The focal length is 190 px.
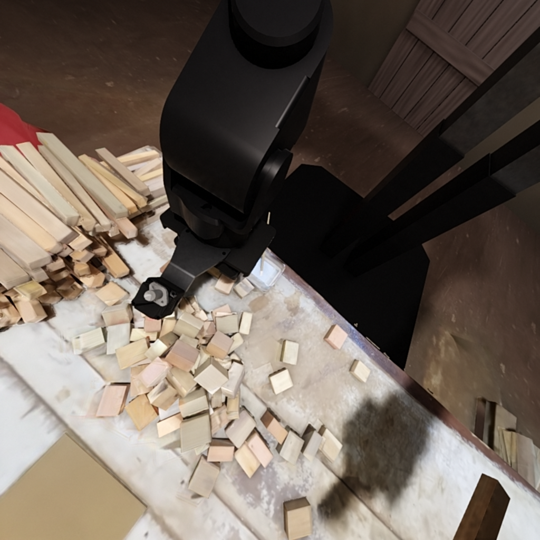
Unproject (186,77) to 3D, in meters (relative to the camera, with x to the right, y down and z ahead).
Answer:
(-0.042, -0.097, 0.097)

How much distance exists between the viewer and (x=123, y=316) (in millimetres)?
256

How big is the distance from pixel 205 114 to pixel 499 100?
1.184ft

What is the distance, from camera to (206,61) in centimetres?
9.7

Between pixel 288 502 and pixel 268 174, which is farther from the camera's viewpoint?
pixel 288 502

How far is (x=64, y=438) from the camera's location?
21.4cm

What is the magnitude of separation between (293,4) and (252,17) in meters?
0.019

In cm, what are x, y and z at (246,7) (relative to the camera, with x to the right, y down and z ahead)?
(-1.1, -11.6, 8.5)

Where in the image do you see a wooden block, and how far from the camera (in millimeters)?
[168,395], 225 millimeters

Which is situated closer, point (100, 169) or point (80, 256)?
point (80, 256)

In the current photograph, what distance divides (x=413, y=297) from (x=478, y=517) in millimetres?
556

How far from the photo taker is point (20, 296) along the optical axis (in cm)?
22.7

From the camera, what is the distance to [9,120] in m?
0.567

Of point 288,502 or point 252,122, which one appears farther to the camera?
point 288,502

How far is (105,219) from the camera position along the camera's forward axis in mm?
237

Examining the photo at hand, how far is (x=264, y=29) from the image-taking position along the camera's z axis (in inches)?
3.36

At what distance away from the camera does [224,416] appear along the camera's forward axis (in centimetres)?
25.2

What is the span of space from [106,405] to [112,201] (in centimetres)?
24.8
